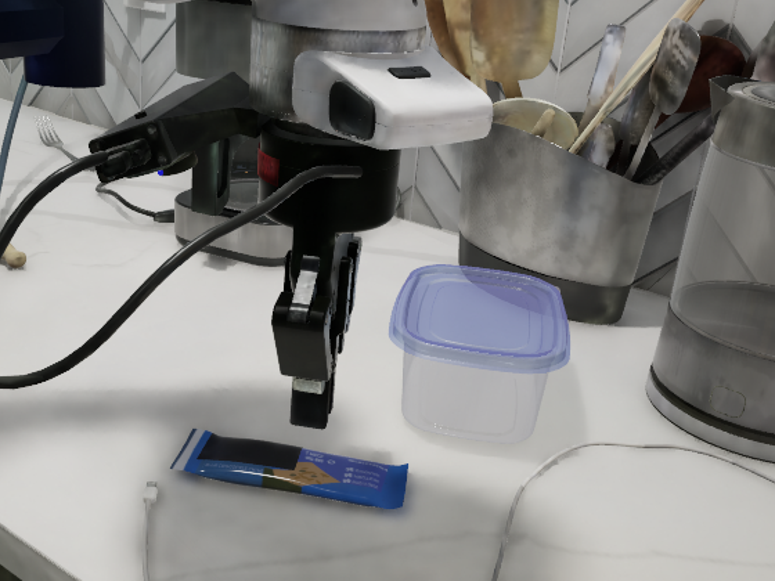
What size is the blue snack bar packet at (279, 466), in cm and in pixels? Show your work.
Actual size ≈ 14.3 cm
Edge pixels: (181, 450), (405, 488)
Apparent size = √((405 - 181)² + (488 - 450)²) = 227 px
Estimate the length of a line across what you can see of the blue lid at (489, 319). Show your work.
Actual size ≈ 12.3 cm
Edge pixels: (393, 305), (570, 331)
Apparent size = √((570 - 393)² + (331 - 305)²) = 179 px
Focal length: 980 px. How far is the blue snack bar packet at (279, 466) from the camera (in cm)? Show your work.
Distance = focal length · actual size / apparent size = 980 · 14.3 / 227 = 61.7 cm
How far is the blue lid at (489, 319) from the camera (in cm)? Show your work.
Distance = focal length · actual size / apparent size = 980 · 12.3 / 179 = 67.3 cm
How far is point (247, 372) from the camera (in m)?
0.744
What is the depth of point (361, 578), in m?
0.532
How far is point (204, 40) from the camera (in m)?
0.887
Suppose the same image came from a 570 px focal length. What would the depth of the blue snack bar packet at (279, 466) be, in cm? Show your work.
Distance = focal length · actual size / apparent size = 570 · 14.3 / 227 = 35.9 cm
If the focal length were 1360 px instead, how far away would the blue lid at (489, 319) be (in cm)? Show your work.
Distance = focal length · actual size / apparent size = 1360 · 12.3 / 179 = 93.5 cm
